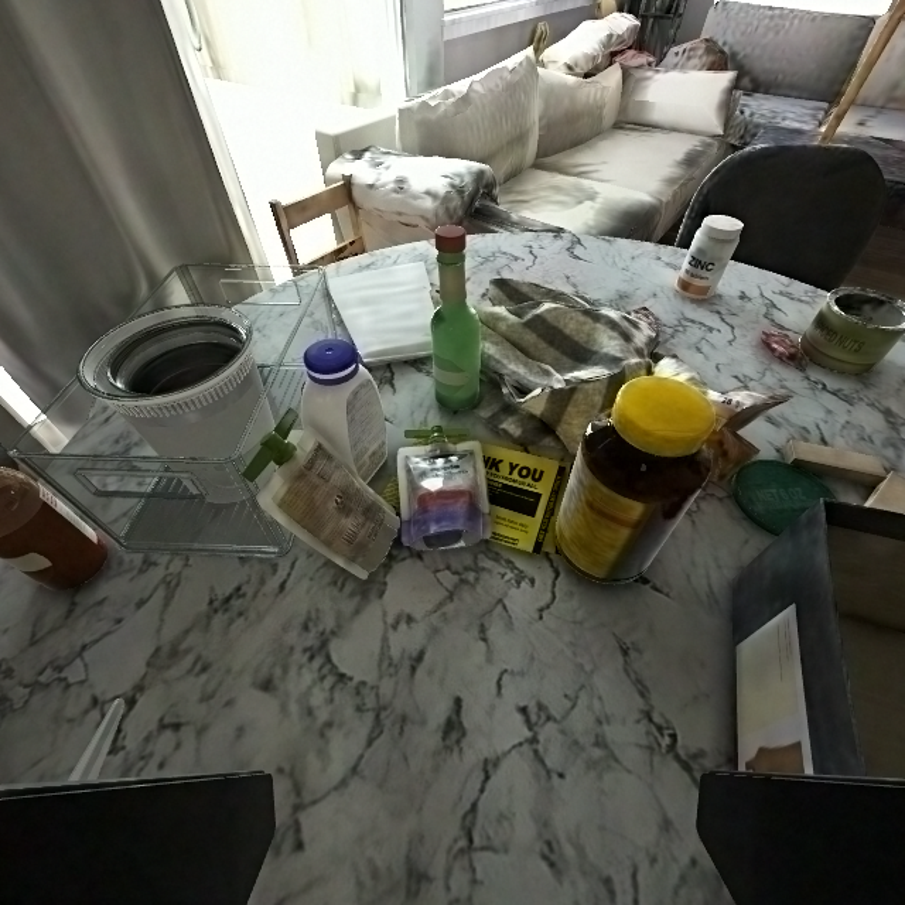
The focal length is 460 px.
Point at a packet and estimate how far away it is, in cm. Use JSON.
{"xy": [447, 497], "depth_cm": 38.4}
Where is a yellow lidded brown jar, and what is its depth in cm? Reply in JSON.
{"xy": [631, 487], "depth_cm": 27.1}
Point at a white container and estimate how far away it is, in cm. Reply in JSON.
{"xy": [218, 398], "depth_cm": 32.6}
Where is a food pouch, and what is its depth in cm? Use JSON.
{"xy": [347, 526], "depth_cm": 33.7}
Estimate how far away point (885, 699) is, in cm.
30.7
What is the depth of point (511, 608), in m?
0.351
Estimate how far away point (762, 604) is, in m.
0.304
